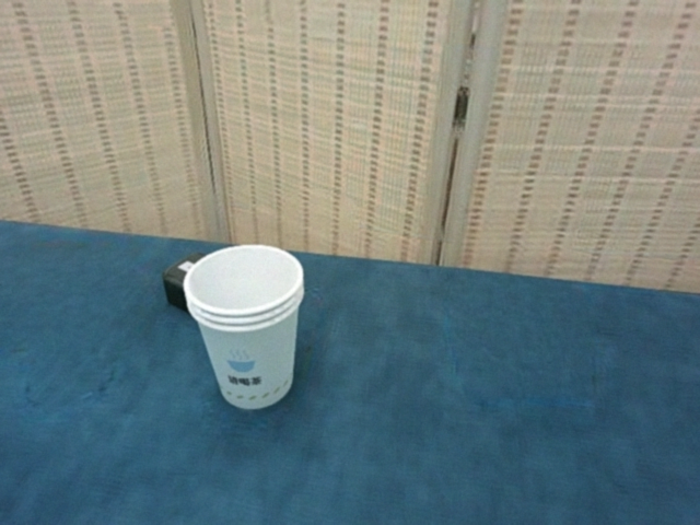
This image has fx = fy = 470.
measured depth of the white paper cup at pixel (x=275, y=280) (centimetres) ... 32
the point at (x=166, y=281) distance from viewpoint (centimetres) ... 39
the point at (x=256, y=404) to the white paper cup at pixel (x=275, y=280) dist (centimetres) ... 8
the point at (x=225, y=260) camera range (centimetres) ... 31
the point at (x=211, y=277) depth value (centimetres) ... 31
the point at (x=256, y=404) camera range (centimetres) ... 31
